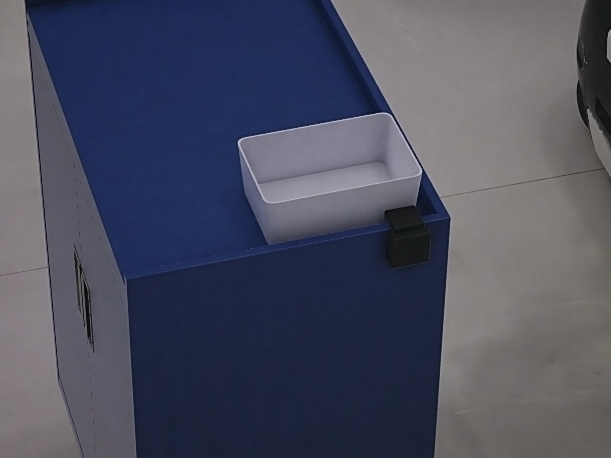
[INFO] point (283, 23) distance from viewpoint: 2.9m.
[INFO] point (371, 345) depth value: 2.7m.
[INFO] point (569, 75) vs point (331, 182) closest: Point (331, 182).
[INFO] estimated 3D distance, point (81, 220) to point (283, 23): 0.4m.
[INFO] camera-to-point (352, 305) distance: 2.6m.
